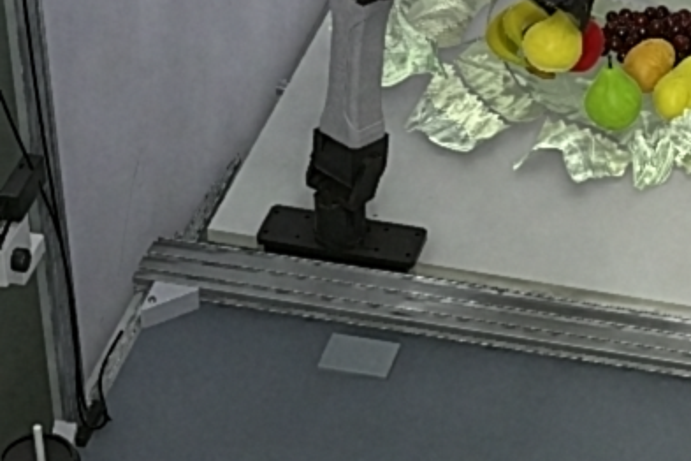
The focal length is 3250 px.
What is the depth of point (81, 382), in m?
3.637
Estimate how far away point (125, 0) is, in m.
3.726
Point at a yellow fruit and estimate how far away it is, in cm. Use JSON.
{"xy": [545, 43], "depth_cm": 407.7}
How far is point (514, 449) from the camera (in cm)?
366.3
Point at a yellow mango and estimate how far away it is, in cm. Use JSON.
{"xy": [676, 87], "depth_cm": 409.2}
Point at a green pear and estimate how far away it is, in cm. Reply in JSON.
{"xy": [621, 109], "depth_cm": 408.3}
